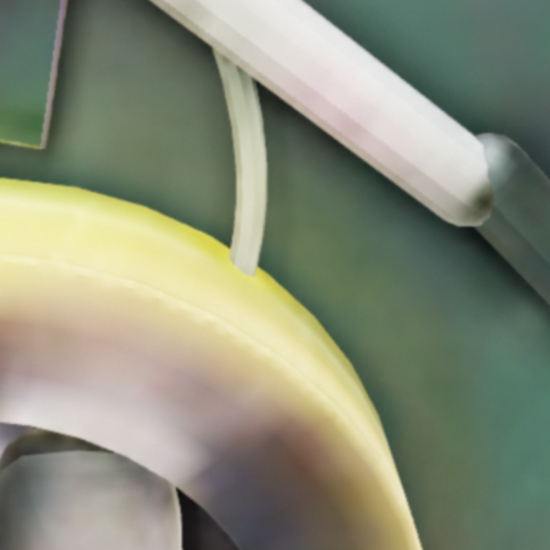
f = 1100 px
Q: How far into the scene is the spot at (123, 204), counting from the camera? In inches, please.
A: Around 4.6 inches.
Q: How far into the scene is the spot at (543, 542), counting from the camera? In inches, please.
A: Around 5.6 inches.
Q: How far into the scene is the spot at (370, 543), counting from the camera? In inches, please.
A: Around 4.5 inches.
